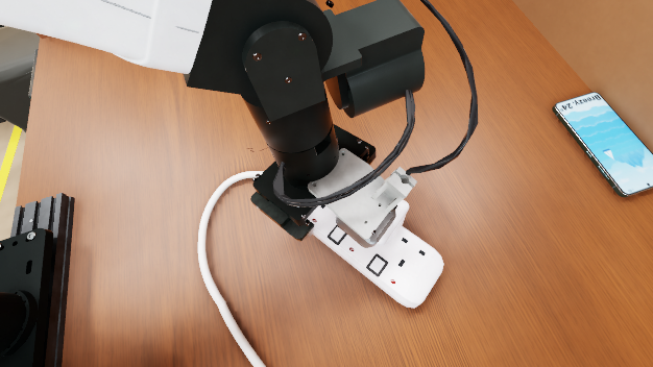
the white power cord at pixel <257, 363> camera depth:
33.2 centimetres
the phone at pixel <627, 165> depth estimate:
35.3 centimetres
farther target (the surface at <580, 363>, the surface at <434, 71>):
the surface at <434, 71>
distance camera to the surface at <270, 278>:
37.4 centimetres
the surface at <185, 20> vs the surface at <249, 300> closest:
the surface at <185, 20>
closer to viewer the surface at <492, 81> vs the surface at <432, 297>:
the surface at <432, 297>
